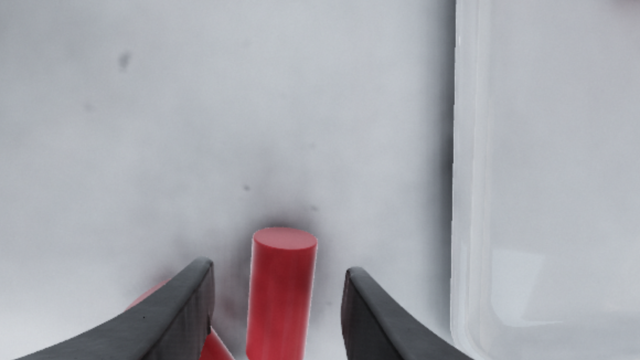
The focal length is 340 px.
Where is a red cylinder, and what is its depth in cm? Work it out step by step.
Position in the image: (270, 334)
Endpoints: (249, 297), (310, 301)
Size in the image = sqrt((310 - 249)**2 + (301 - 297)**2) = 61 px
Real size ~ 2.3 cm
Distance from the camera = focal length * real size / size in the image = 340 * 2.3 / 61 = 12.8 cm
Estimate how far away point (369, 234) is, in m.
0.14
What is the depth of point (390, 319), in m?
0.08
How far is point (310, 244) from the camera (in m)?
0.12
